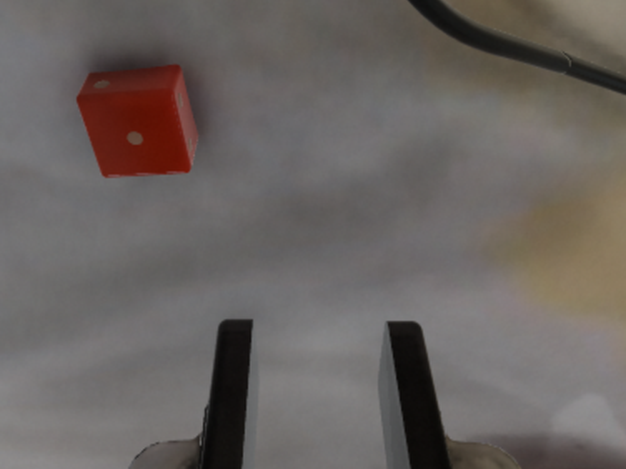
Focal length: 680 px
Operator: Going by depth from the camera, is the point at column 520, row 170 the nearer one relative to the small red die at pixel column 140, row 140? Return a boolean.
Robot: false
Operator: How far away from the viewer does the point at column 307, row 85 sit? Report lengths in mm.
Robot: 124
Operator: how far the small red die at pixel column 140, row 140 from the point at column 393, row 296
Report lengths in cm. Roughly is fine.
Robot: 8
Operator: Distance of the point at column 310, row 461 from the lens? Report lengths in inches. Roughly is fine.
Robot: 8
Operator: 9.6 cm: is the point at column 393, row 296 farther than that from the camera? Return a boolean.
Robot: true
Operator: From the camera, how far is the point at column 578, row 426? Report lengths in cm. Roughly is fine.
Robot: 21
